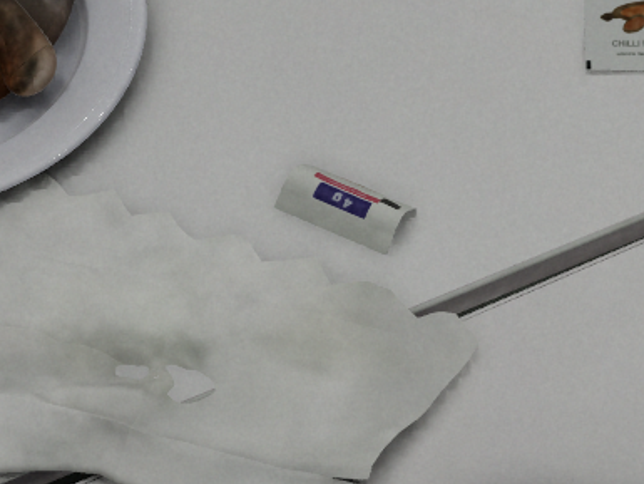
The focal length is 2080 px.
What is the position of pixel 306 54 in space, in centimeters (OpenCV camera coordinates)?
(-0.6, -7.8, 86.3)

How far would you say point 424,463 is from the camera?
0.748 meters

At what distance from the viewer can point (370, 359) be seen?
77.1cm

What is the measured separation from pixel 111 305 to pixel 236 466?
0.081 m

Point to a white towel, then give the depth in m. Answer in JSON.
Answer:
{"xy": [347, 387], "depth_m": 0.764}

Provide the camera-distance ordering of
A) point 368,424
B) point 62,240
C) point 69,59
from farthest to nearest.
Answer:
point 69,59 > point 62,240 > point 368,424

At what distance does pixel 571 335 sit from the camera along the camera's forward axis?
0.777 metres

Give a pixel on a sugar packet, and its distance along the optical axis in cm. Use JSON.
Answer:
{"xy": [337, 205], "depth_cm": 80.6}

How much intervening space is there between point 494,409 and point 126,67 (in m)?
0.212

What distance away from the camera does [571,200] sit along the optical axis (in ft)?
2.668

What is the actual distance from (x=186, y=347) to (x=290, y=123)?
0.116m

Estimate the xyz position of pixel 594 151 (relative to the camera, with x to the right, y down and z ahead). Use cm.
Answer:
(10.9, -3.6, 82.7)

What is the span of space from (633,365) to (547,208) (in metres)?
0.078

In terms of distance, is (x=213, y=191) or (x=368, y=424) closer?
(x=368, y=424)

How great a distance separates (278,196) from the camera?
0.815 m

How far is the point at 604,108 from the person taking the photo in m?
0.840

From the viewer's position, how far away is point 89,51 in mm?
858

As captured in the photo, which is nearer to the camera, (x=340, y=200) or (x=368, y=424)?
(x=368, y=424)

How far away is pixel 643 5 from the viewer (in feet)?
2.847
